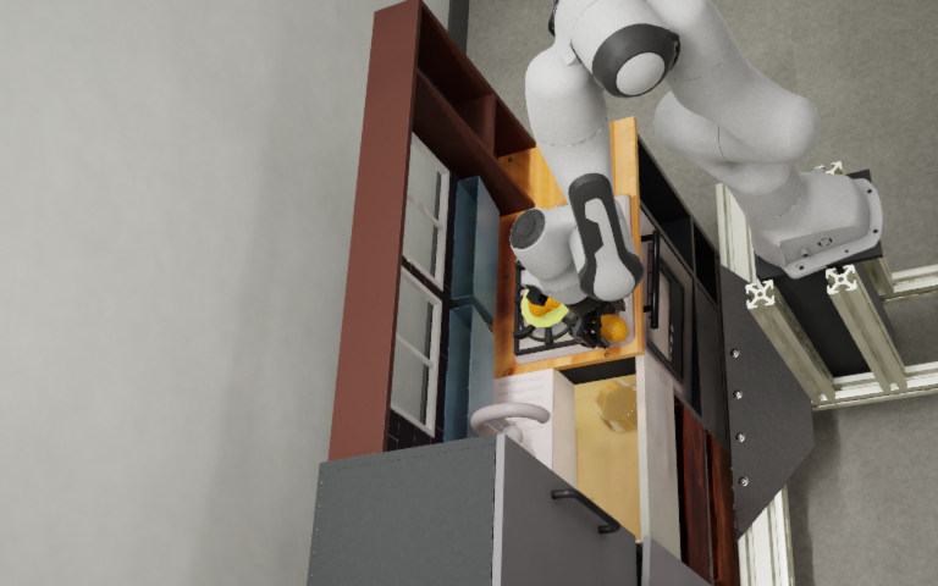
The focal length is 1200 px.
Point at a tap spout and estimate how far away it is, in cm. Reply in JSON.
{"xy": [529, 409], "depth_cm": 192.9}
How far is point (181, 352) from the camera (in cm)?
215.4
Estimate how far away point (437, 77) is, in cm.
227.1
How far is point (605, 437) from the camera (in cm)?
218.7
